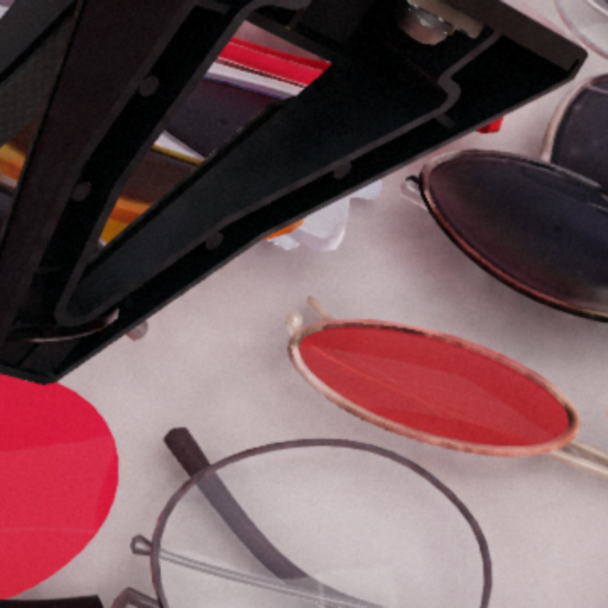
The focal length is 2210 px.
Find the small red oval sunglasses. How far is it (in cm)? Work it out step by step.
Location: (499, 414)
Endpoints: (287, 348), (578, 427)
Size in pixels = sqrt((578 - 287)^2 + (427 - 348)^2) = 302 px
Physical size: about 5.1 cm
Depth = focal length * physical size / size in pixels = 2210 * 5.1 / 302 = 37.3 cm
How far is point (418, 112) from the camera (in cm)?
27.8
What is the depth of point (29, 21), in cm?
31.7
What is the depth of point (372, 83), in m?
0.284
